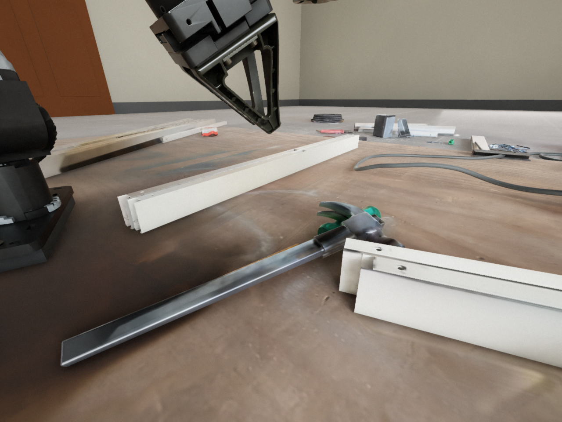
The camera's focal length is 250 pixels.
Q1. What's the 3D distance the white metal profile at <352, 256> to the long white profile at <515, 322>?
A1. Measured in 3D, the distance from the white metal profile at <352, 256> to the long white profile at <515, 322> is 10.4 centimetres.

Q2. Guess how far the grey cord at <435, 165> is from the lens.
A2. The camera is separated from the grey cord at <435, 165> by 43.3 centimetres.

Q3. Could you figure out which of the white metal profile at <352, 256> and the point at <223, 238> is farther away?
A3. Of the white metal profile at <352, 256> and the point at <223, 238>, the one with the larger depth is the point at <223, 238>.

Q4. Tell me if the long white profile at <515, 322> is nearer to the camera than 40 centimetres. (Y/N)
A4. Y.

Q5. Tell me the distance from the camera to the point at <42, 392>.
A5. Along the camera's viewing axis, the point at <42, 392> is 14.3 centimetres out.

Q6. Which is nearer to us in this shot, the point at <340, 352> or the point at <91, 236>?
A6. Between the point at <340, 352> and the point at <91, 236>, the one closer to the camera is the point at <340, 352>.

